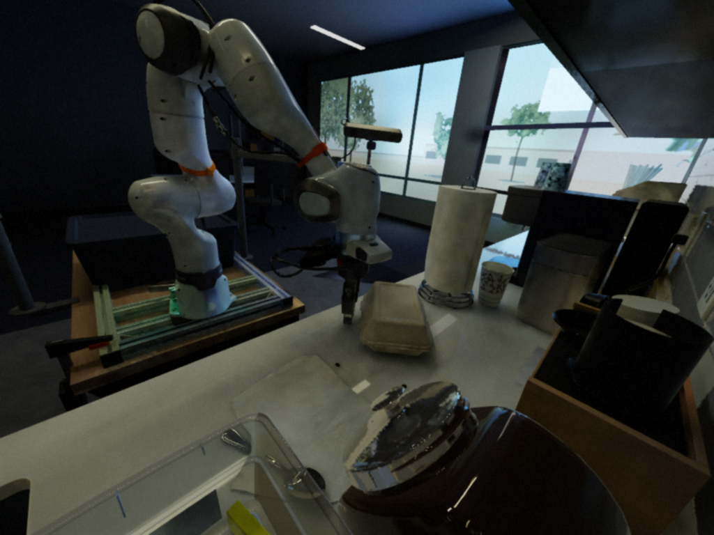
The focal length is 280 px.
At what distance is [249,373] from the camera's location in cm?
51.0

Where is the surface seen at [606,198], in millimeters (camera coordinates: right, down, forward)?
(686, -190, 765)

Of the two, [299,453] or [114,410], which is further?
[114,410]

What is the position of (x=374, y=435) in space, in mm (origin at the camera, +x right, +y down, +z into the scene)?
(15, 152, 251)

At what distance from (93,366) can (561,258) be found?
114.4 cm

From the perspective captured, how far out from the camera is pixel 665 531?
0.796 ft

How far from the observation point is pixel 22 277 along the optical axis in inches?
32.05

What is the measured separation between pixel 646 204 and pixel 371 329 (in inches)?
36.64

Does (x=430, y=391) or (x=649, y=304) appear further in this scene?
(x=649, y=304)

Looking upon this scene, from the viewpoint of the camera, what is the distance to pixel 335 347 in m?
0.596

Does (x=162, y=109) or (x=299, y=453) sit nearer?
(x=299, y=453)

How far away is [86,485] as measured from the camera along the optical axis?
32.9cm

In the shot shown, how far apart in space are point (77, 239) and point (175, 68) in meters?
0.745

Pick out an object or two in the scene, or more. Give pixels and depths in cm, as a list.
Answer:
- black canister (645, 358): 22.0 cm
- tan takeout food container (404, 316): 58.7 cm
- white patterned paper cup (491, 285): 79.5 cm
- white paper towel roll (461, 247): 72.9 cm

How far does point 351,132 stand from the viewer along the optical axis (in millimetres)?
812

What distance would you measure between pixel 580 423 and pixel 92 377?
903 mm

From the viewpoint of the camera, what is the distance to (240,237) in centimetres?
128.9

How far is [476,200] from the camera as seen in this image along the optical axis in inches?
26.82
